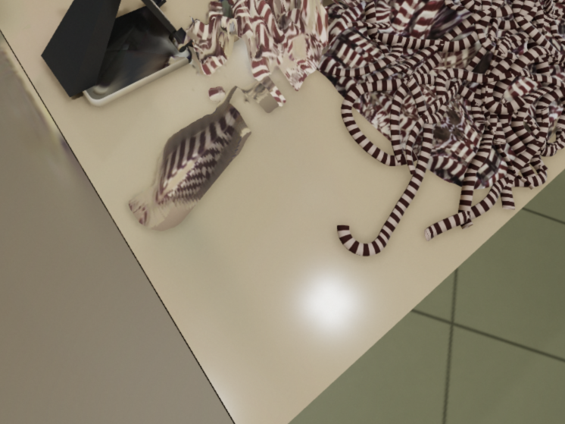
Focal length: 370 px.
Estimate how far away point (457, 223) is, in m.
0.371
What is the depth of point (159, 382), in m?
0.290
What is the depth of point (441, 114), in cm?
40.4
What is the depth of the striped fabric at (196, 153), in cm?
35.8
